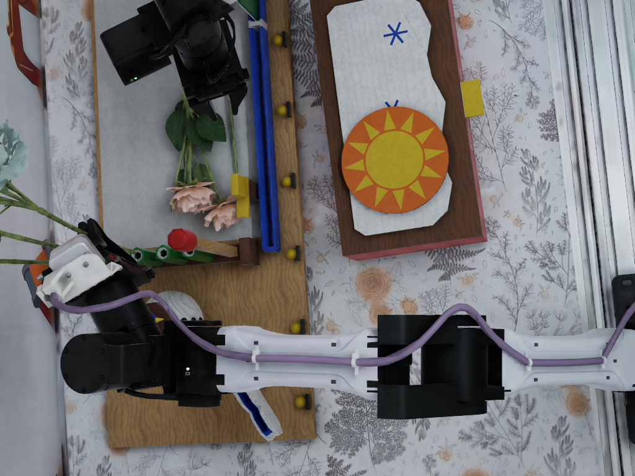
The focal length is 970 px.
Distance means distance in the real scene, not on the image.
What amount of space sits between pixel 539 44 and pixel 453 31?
0.394 feet

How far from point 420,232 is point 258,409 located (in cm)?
28.9

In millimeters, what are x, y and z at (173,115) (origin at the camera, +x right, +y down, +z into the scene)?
(-194, -165, 1305)

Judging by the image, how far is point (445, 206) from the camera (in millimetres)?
1148

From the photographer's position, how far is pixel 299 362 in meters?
0.88

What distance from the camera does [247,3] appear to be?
1.25m

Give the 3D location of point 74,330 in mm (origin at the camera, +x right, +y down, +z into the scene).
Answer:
(-338, 128, 1350)

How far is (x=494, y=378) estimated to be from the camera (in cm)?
90.6

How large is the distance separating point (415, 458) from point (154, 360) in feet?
1.38

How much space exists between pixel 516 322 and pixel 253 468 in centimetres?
39.1

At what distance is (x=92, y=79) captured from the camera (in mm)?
1379

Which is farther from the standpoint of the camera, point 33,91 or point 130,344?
point 33,91

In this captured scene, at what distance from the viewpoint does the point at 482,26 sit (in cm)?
125.0

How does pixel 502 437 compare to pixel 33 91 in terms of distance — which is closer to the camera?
pixel 502 437

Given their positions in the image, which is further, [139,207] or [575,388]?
[139,207]

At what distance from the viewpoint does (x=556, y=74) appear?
124.1 centimetres

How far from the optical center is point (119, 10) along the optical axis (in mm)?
1364
